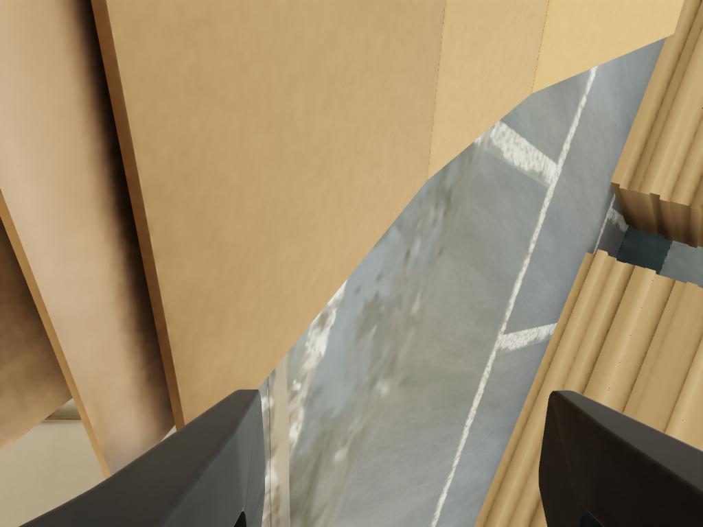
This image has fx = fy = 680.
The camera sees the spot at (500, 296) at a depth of 107.9 cm.
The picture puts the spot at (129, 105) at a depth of 6.6 cm.
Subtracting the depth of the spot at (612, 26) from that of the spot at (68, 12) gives -17.2 cm.
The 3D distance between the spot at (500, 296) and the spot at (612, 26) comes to 86.9 cm.
